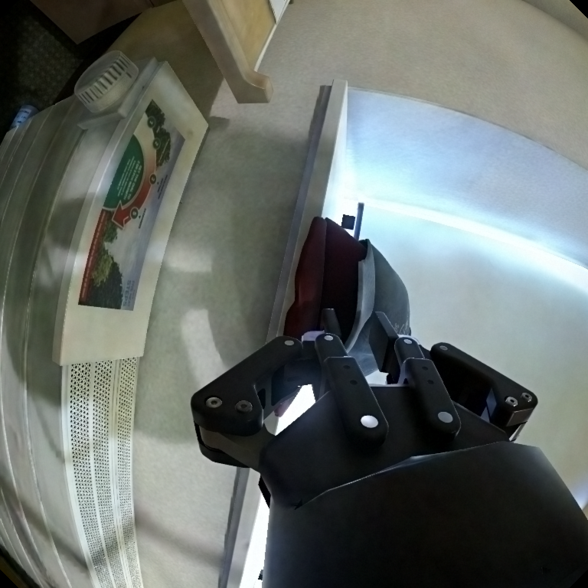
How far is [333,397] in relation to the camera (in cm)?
8.9

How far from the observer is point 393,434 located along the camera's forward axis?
7.2 cm

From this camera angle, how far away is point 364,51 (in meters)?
0.304

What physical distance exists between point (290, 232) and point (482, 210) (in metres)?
0.485

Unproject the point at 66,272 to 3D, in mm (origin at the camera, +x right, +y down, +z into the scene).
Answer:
(-185, -17, 172)

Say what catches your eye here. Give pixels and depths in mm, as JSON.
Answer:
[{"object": "light beige wooden furniture", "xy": [222, 24], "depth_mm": 130}]

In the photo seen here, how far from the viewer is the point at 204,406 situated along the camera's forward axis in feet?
0.253

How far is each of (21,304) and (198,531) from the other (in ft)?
1.129

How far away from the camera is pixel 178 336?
288mm

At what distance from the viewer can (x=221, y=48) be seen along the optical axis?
15.4 cm

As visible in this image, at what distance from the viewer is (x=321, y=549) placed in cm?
3.0

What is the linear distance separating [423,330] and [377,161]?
37.4 centimetres

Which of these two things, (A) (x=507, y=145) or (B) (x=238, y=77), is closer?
(B) (x=238, y=77)

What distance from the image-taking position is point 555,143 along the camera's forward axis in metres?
0.245

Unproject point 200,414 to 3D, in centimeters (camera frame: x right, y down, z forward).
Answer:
(-2.8, 3.7, 7.5)

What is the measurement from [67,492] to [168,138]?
0.381m

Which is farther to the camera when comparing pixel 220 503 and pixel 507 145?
pixel 507 145

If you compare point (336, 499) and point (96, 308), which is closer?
point (336, 499)
